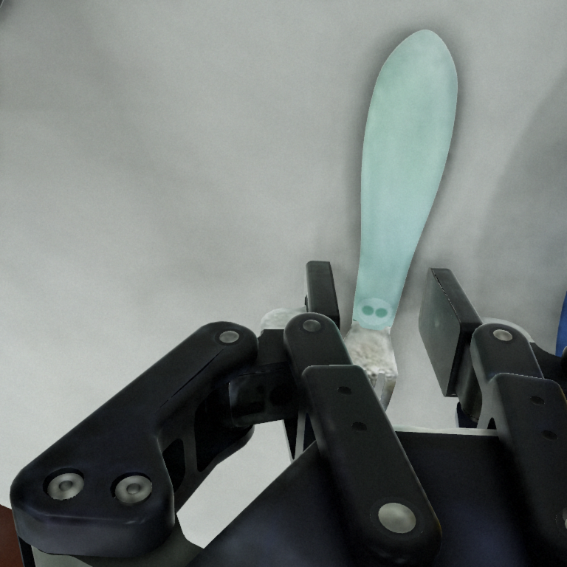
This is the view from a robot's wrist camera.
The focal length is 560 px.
> Is the spot at pixel column 288, row 221 nearer than 9 cm to the camera or not? (yes/no)
No.
> Is the fork at column 402, row 139 nearer than 28 cm to the camera or not? (yes/no)
Yes.
> Is the spot at pixel column 328, row 189 nearer than 37 cm to the camera or not? (yes/no)
Yes.
> Is the spot at pixel column 393, row 491 nearer than 16 cm to the camera or not? (yes/no)
Yes.
